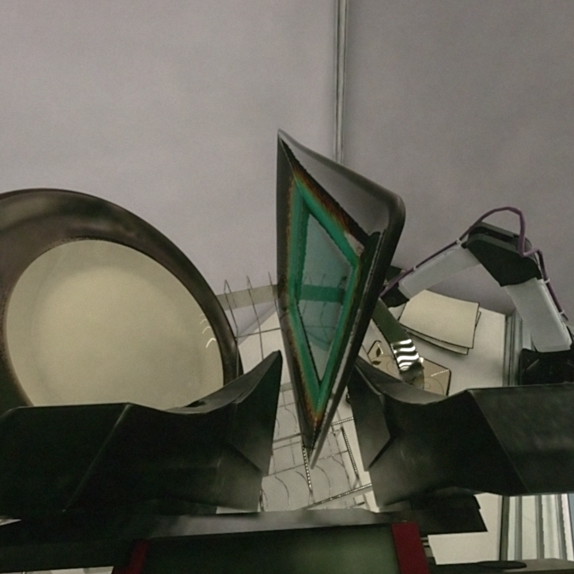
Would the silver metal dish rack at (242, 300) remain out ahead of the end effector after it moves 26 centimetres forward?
No.
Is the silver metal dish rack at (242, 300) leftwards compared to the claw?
Yes.
